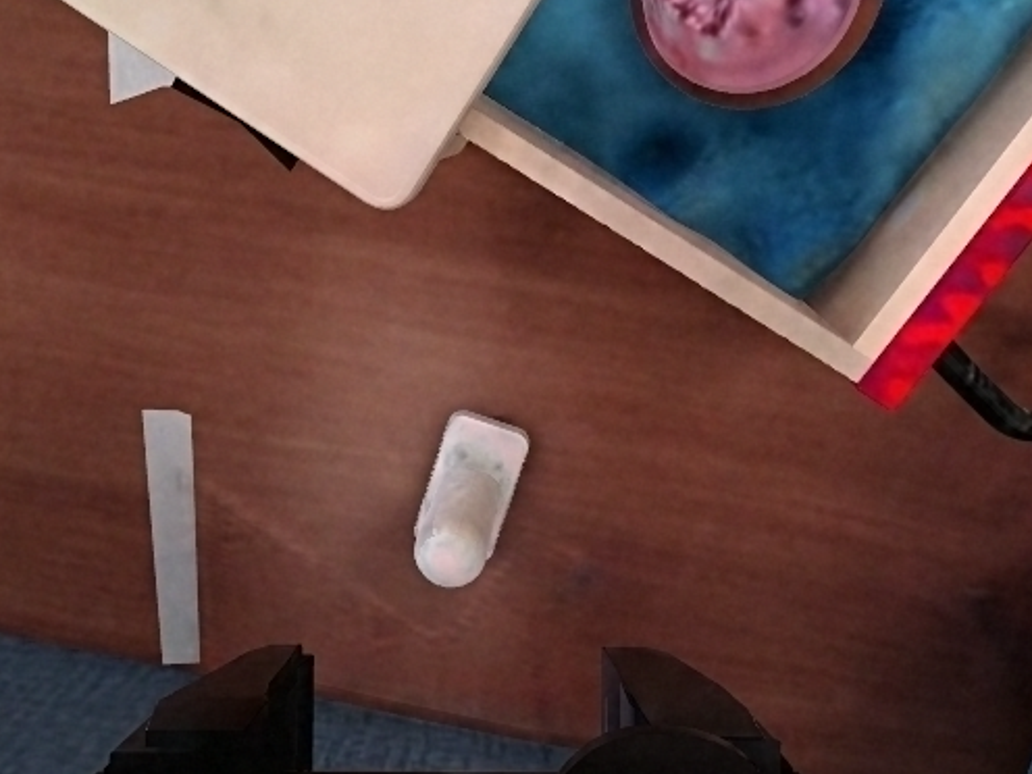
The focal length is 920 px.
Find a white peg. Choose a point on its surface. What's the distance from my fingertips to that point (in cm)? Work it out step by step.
Where the fingertips would meet: pixel (458, 707), depth ~ 16.8 cm
White peg: pixel (450, 496), depth ~ 26.2 cm
Forward = object depth - fingertip depth = 26.2 - 16.8 = 9.4 cm
Right of the fingertips ~ -0.5 cm
Down from the fingertips ~ -2.2 cm
Straight-line distance = sqrt(forward**2 + right**2 + down**2) = sqrt(9.4**2 + (-0.5)**2 + (-2.2)**2) = 9.7 cm
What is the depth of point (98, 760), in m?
0.285
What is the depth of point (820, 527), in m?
0.286
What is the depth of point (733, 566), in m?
0.293
